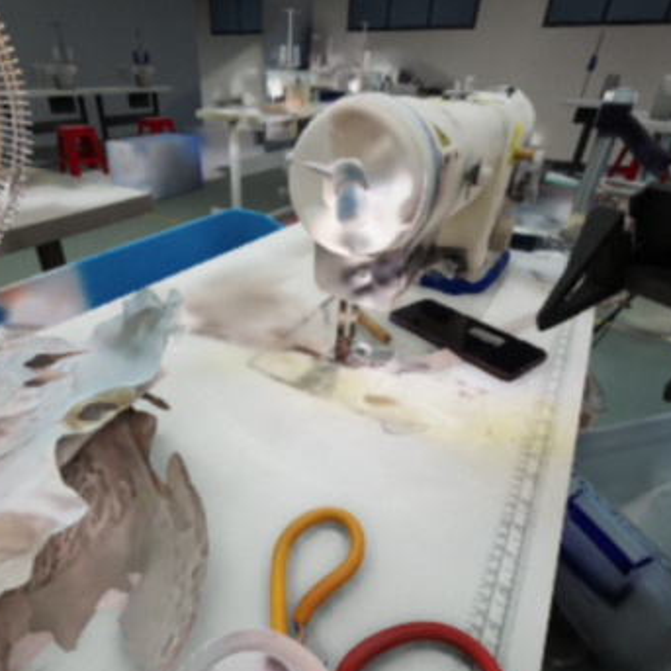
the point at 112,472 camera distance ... 284mm.
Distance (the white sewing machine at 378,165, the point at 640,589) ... 934mm.
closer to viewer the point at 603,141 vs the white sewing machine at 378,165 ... The white sewing machine at 378,165.
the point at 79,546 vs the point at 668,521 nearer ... The point at 79,546.
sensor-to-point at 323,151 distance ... 337mm.
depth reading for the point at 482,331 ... 526mm.
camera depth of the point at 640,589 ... 851mm.
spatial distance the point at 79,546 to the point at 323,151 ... 310mm.
